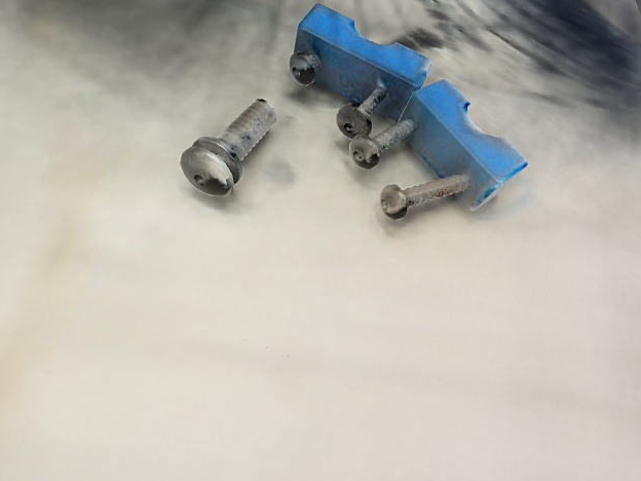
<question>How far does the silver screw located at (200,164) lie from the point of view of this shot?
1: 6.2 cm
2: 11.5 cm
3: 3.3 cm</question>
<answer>1</answer>
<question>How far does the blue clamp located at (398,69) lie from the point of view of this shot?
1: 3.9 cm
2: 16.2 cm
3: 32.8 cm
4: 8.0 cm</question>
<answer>4</answer>
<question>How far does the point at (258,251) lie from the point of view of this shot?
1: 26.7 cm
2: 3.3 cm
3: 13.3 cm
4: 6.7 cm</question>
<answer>4</answer>
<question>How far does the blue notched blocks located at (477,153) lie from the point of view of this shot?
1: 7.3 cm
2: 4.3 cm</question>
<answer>1</answer>
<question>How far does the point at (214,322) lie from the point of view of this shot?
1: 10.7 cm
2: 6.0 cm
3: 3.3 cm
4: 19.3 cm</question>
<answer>2</answer>
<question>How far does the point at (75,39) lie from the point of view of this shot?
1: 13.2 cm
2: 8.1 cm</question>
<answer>2</answer>
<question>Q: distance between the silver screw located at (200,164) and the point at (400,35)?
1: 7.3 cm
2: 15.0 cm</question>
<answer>1</answer>
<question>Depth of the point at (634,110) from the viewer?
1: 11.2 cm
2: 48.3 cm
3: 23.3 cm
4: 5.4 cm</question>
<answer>1</answer>
